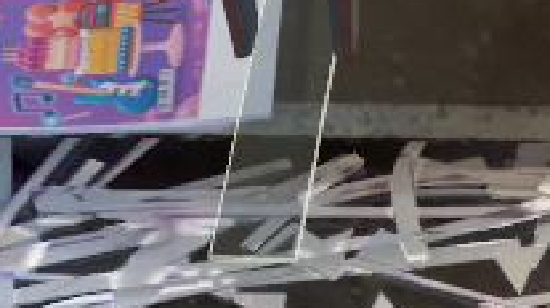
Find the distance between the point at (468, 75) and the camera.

1.62 m

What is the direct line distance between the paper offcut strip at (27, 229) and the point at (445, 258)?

0.19 m

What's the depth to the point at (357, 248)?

1.58 m

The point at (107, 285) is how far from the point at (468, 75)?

0.19 m

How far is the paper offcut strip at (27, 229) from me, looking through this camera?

1.62 m

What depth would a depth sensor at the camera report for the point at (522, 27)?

1.64 m

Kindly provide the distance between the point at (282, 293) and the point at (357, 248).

0.04 m

